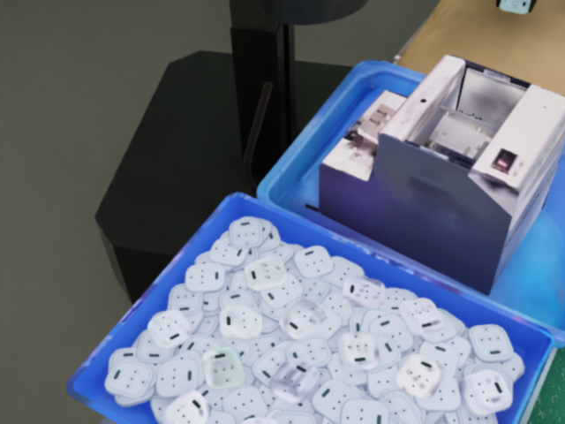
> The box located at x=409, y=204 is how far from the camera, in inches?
24.8
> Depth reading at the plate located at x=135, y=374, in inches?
23.0
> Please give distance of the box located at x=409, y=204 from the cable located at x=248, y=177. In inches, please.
7.6
